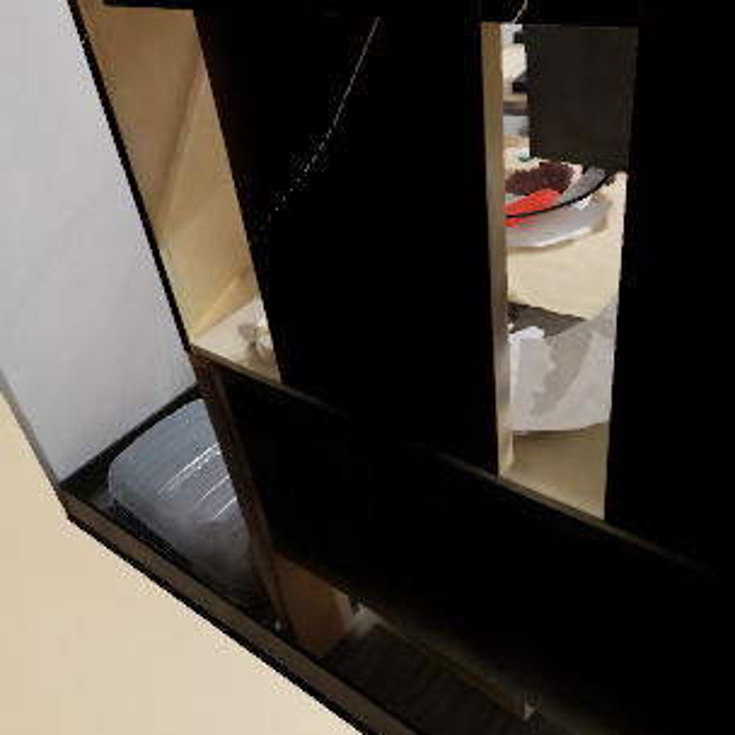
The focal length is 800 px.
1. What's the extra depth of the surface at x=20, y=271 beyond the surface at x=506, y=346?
~0.97 m
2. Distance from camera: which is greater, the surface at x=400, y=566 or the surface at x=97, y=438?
The surface at x=97, y=438
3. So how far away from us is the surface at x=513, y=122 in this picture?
~3.07 m
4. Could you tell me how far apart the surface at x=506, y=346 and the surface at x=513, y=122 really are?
~2.56 m
